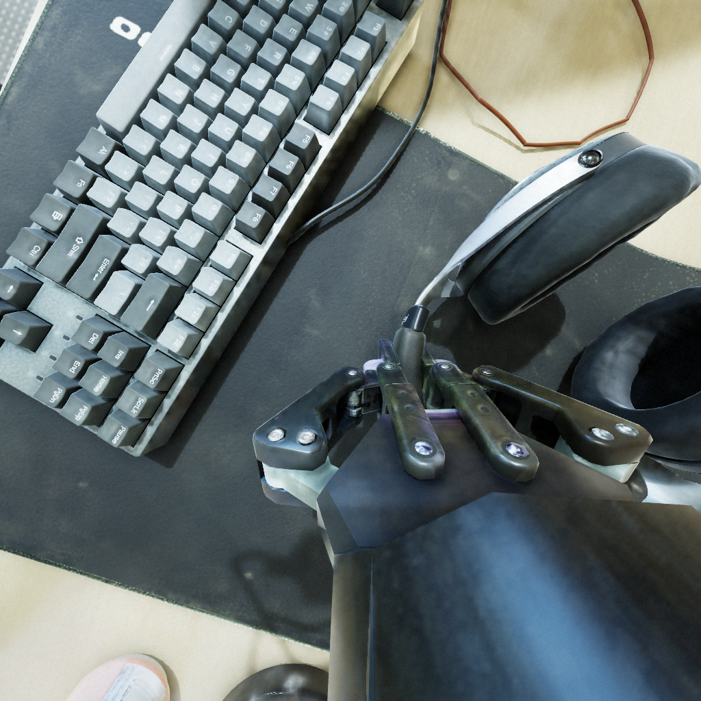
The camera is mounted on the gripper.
Could you estimate how far the black keyboard cable near (321, 215) is from the camera? No need to be exact. Don't use digits.
Answer: Eighteen centimetres.
Measure the red mouse cable near (497, 113) to the black headset near (517, 250), straight line. No need to be exact. Don't use digits.
Answer: Sixteen centimetres.
In three-dimensional space, how far apart are the surface at (87, 320) and the surface at (335, 196)? No need to be exact. Don't use digits.
Answer: Eighteen centimetres.
Work out how far the surface at (115, 146) is from the camera's viewpoint. No need to be exact. Don't use digits.
Answer: Fifteen centimetres.
Tell me which of the red mouse cable near (497, 113) and the black headset near (517, 250) sits nearer to the lens.
Answer: The black headset.
Depth of the surface at (15, 273) from the viewer? No need to be exact. Don't use digits.
Answer: Fifteen centimetres.
What's the as-the-crow-flies distance from the surface at (15, 273) to the black keyboard cable near (321, 215)? No need to be exact. Don't use digits.
Answer: Nineteen centimetres.
